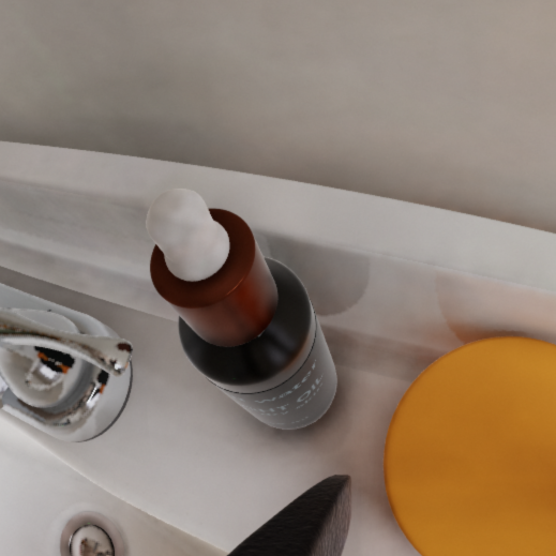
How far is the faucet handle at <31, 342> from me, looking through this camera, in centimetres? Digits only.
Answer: 12.8
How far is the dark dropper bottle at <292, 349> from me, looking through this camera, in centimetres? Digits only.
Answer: 11.9
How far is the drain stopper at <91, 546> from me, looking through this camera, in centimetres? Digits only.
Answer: 29.3
